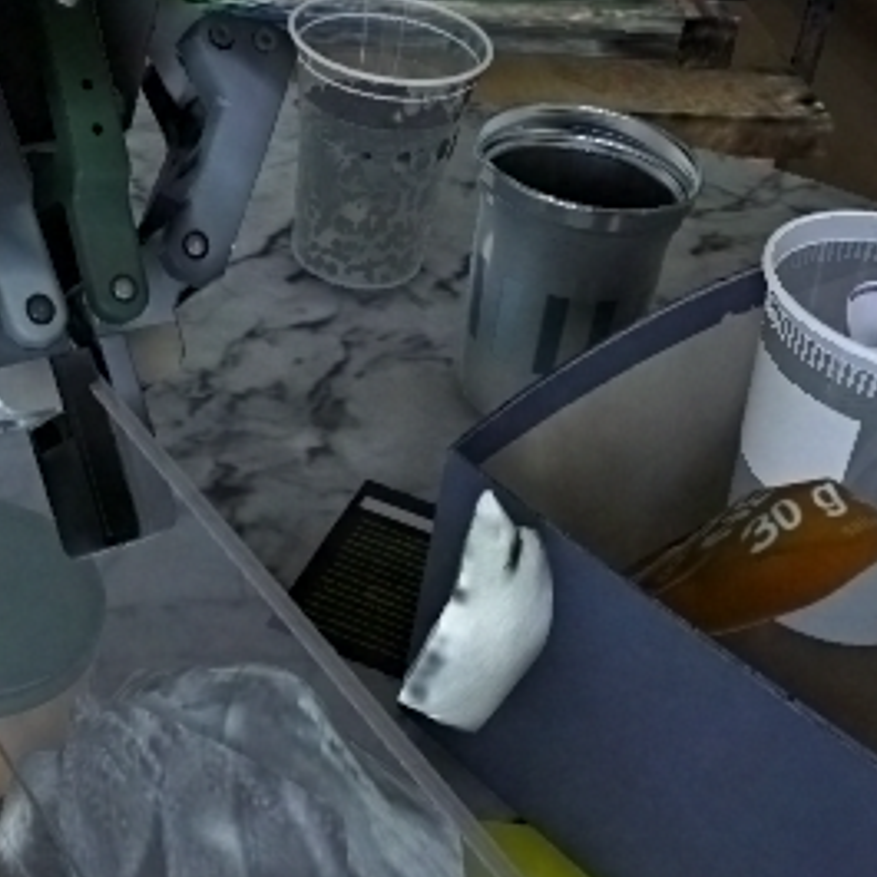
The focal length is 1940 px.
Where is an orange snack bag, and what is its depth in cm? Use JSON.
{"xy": [776, 547], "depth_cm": 65.1}
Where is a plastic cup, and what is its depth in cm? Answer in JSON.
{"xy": [332, 34], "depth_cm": 93.9}
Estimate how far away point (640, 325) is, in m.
0.720
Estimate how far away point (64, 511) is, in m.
0.358
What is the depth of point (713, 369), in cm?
77.1
